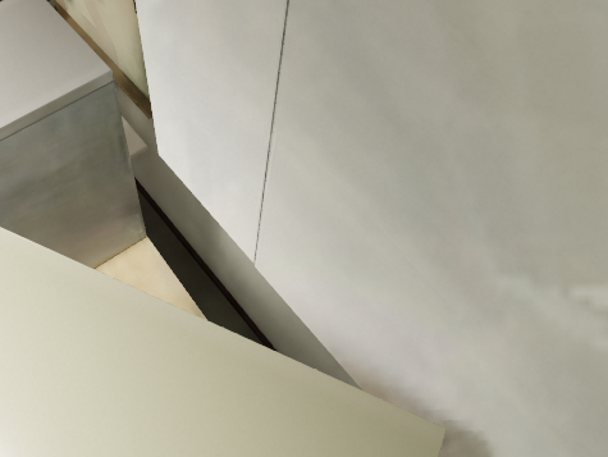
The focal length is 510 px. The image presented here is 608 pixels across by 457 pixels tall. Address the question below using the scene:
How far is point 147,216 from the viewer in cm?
268.7

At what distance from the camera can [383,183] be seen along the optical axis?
63.9 centimetres

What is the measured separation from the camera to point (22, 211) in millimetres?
1123

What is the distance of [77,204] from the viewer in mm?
1253

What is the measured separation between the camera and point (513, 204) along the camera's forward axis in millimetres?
521

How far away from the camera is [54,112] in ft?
3.308

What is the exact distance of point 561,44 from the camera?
0.422 metres

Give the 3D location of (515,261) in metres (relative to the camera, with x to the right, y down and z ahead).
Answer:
(0.185, 0.035, 0.554)

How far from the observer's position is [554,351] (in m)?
0.577

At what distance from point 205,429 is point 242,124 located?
46.3 cm

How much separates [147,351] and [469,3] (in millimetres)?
505

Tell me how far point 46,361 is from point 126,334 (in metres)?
0.114

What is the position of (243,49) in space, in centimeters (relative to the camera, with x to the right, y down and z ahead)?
(-9.0, -23.8, 71.1)

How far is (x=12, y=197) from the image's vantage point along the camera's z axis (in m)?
1.070

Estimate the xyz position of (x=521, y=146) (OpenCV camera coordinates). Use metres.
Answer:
(0.162, -0.063, 0.485)

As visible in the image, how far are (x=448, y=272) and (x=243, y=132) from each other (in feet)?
1.243
